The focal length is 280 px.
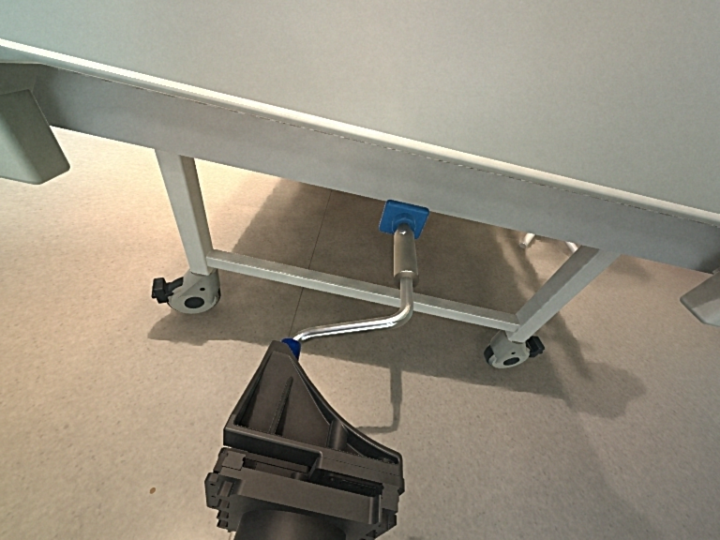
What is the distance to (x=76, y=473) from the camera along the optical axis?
42.5 cm

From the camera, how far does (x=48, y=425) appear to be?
0.459 meters

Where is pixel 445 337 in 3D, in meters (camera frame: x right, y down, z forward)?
(0.233, 0.182, 0.756)

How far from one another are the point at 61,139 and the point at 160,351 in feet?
3.665

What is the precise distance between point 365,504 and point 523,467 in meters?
0.602

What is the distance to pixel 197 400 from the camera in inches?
20.78

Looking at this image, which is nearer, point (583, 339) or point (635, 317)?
point (583, 339)

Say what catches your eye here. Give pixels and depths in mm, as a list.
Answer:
- blue handled bed crank (402, 243): 289 mm

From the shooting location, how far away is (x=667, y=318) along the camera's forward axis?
1.022 m

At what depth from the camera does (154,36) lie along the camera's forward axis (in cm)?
19.5

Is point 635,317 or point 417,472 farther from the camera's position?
point 635,317

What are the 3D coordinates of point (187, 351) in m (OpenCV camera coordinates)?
(-0.367, 0.172, 0.591)

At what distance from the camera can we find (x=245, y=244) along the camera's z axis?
33.86 inches

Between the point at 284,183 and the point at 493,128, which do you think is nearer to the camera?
the point at 493,128

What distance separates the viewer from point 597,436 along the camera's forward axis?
0.637m

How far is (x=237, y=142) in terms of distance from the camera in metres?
0.300

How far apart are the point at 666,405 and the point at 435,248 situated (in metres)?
0.753
